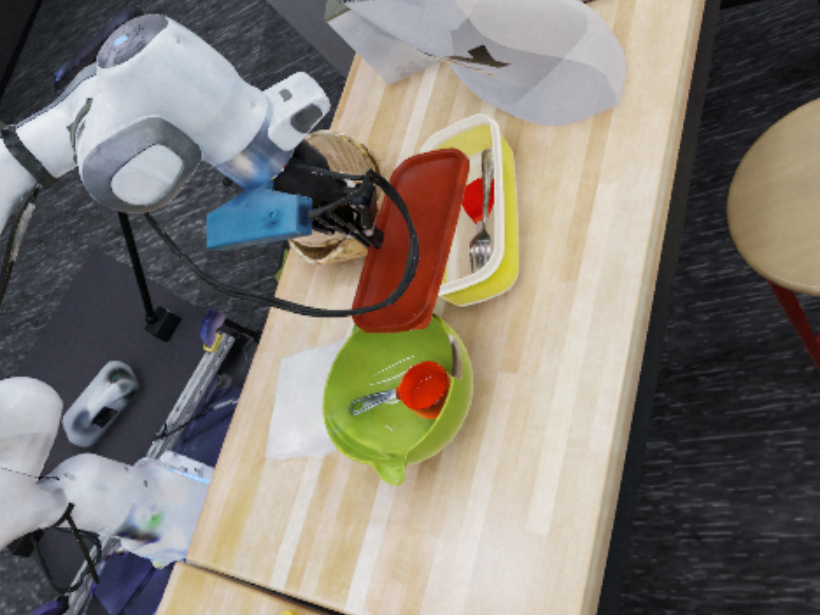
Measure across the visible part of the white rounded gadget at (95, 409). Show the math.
Actual size ~ 18.7 cm
Opposite edges: (70, 441), (130, 368)
Apparent size = sqrt((130 - 70)**2 + (441 - 368)**2) = 94 px
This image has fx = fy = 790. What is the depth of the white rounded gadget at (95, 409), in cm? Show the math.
Depth = focal length * actual size / apparent size = 790 * 18.7 / 94 = 157.2 cm
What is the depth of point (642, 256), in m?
0.86
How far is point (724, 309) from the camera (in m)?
1.84
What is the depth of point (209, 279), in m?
0.78
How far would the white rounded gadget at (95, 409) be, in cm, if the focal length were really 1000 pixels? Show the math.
Depth = focal length * actual size / apparent size = 1000 * 18.7 / 94 = 198.9 cm
